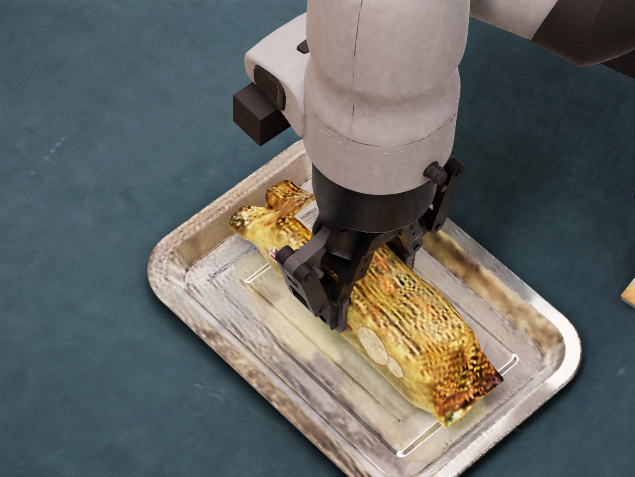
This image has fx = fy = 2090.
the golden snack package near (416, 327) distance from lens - 1.30 metres.
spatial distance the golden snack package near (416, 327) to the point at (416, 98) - 0.22 metres.
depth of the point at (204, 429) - 1.32 metres.
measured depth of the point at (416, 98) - 1.12 metres.
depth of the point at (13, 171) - 1.43 metres.
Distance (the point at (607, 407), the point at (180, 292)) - 0.29 metres.
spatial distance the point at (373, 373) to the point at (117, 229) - 0.20 metres.
